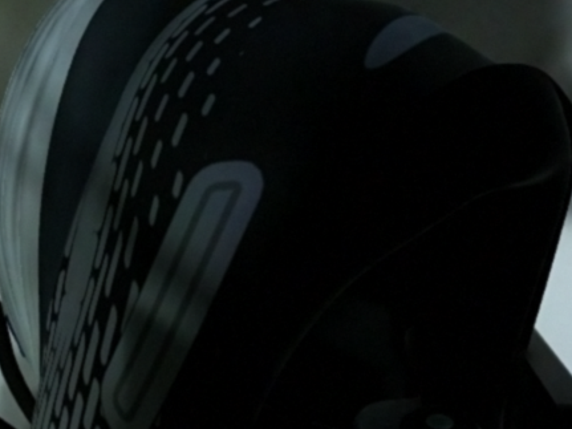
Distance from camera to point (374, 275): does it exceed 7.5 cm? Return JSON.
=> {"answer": true}
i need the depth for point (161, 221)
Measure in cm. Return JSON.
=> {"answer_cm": 12.4}
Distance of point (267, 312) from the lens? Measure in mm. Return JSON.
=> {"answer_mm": 111}
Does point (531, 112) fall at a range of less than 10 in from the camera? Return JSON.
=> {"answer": true}
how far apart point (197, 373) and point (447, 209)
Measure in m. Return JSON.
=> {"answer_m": 0.043}
